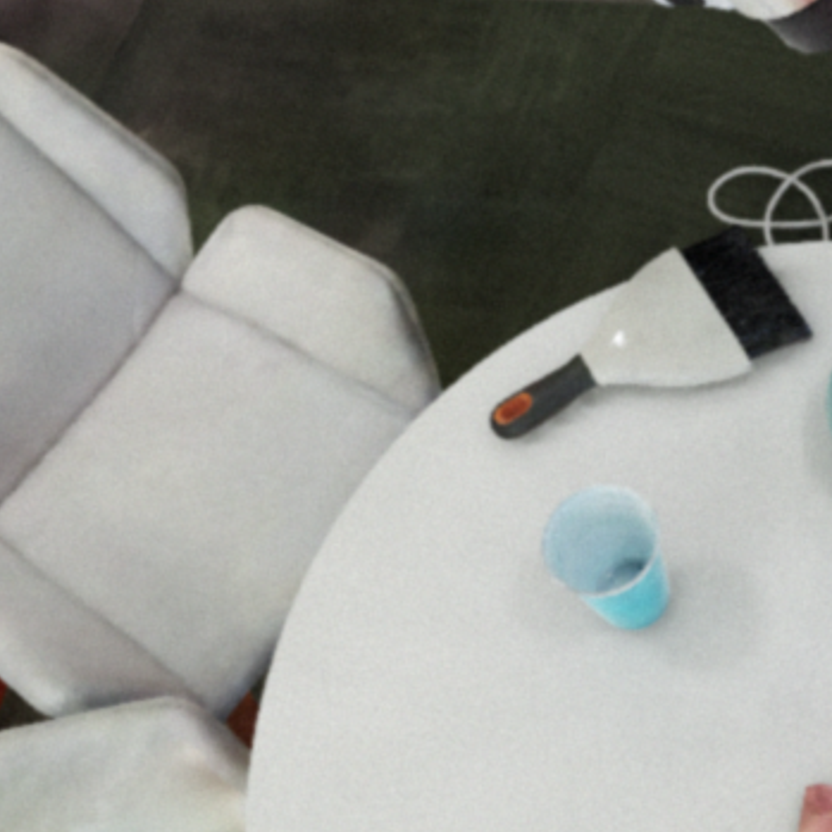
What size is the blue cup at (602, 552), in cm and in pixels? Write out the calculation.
Physical size ≈ 11.8 cm
Edge pixels: (592, 484), (613, 624)
Size in pixels = √((613 - 592)² + (624 - 484)²) = 142 px
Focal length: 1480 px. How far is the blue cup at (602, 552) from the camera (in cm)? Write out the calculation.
Distance = focal length · physical size / size in pixels = 1480 · 11.8 / 142 = 123.0 cm
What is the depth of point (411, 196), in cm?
249.0
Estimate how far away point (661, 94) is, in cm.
244.2
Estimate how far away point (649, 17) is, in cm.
252.7
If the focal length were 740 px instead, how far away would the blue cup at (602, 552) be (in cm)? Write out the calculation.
Distance = focal length · physical size / size in pixels = 740 · 11.8 / 142 = 61.5 cm
